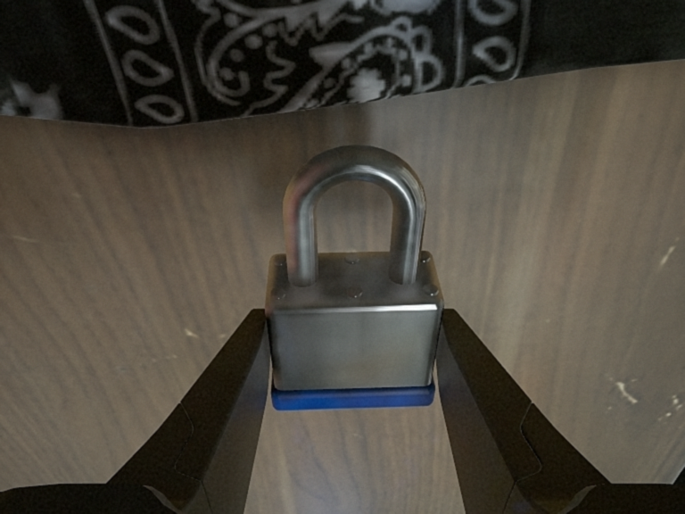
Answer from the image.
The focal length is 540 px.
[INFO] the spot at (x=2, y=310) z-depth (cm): 20
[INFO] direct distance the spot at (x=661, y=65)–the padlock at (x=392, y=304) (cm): 11
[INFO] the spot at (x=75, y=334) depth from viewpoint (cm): 21
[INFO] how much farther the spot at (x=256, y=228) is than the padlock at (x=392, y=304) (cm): 6
